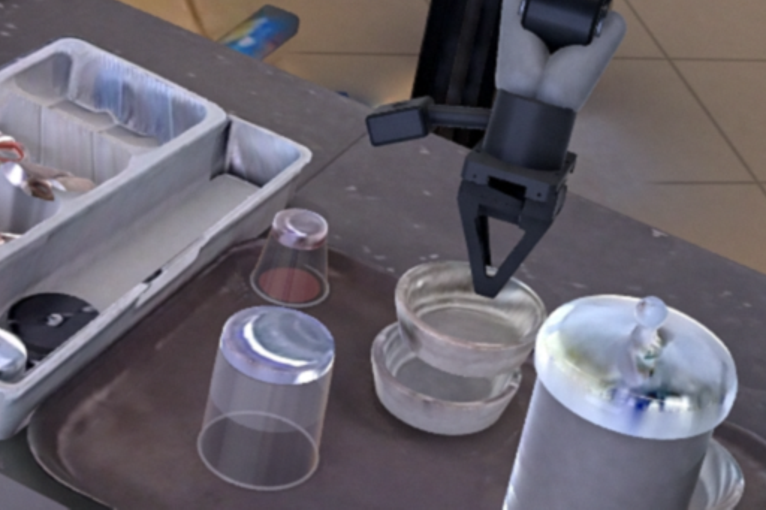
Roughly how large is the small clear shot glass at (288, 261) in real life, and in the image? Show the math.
Actual size: about 7.0 cm
Endpoints: (287, 209), (290, 306)
Size in the image = sqrt((290 - 287)^2 + (306 - 209)^2) = 97 px
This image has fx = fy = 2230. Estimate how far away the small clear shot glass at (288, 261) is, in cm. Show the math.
Distance from the camera = focal length * actual size / size in the image = 2230 * 7.0 / 97 = 160.9 cm
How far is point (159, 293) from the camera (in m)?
1.558
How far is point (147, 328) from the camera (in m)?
1.537
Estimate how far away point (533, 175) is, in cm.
148.4
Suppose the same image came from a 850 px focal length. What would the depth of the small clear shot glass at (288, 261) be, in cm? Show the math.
Distance from the camera = focal length * actual size / size in the image = 850 * 7.0 / 97 = 61.3 cm
